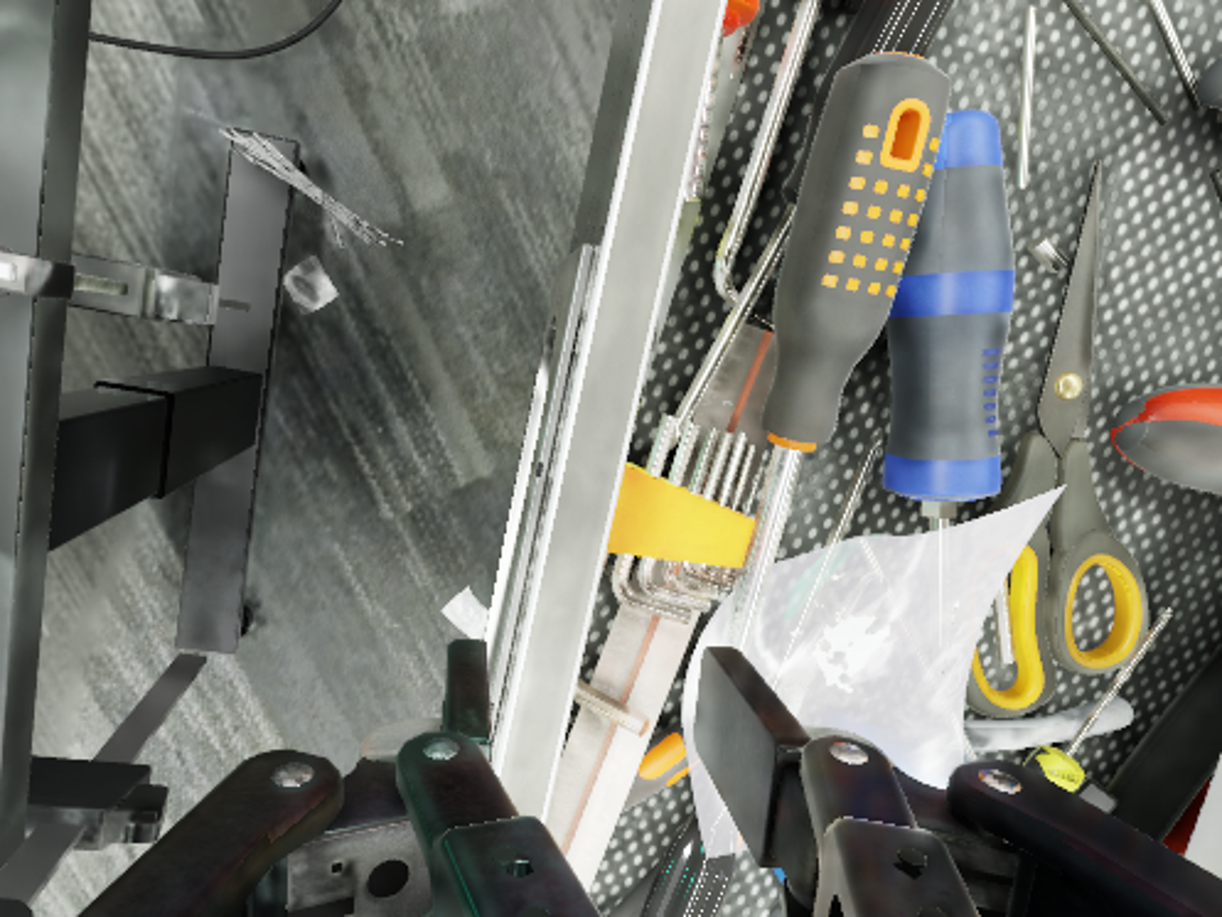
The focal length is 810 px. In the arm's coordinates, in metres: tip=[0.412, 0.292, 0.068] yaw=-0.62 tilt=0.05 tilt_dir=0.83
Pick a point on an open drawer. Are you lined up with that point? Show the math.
Open drawer: pixel (581, 409)
Going straight down, the gripper lands at: (551, 589)
Error right in the image ≈ 0.005 m
Error up in the image ≈ 0.049 m
Image right, in the arm's axes = (cos(yaw), sin(yaw)) = (cos(-0.62), sin(-0.62)) = (0.814, -0.581)
Image up, in the arm's axes = (-sin(yaw), cos(yaw)) = (0.581, 0.814)
Move = error right × image right + error up × image up = 0.005 × (0.814, -0.581) + 0.049 × (0.581, 0.814) = (0.033, 0.037) m
Target = tip + move = (0.412, 0.292) + (0.033, 0.037) = (0.445, 0.329) m
Length of the move = √(0.033² + 0.037²) = 0.050 m
Lined up (within 0.02 m)? 0.050 ≥ 0.02, so no
